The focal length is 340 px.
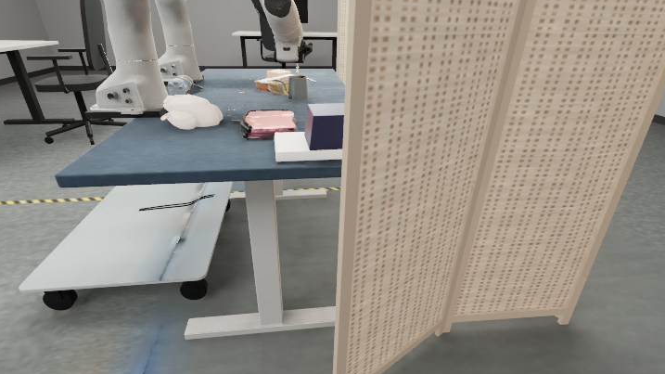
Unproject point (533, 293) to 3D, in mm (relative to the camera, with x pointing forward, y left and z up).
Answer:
(1170, -703, -373)

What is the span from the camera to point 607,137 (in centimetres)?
95.1

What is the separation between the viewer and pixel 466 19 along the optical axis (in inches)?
25.74

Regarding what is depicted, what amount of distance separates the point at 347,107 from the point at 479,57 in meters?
0.37

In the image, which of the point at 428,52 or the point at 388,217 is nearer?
the point at 428,52

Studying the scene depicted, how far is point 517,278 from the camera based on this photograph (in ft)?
3.71

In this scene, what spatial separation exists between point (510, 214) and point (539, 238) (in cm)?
15.4

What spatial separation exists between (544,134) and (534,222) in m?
0.28

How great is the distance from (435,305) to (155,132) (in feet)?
3.21

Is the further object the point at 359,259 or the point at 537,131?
the point at 537,131

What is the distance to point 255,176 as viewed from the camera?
69.5 cm

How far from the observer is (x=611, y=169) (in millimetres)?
1005

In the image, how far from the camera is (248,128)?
2.840ft

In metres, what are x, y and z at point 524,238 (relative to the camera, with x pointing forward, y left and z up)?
(1.055, -0.604, -0.160)

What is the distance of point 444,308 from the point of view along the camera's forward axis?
3.684 ft

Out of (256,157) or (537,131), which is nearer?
(256,157)

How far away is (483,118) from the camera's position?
2.732 ft
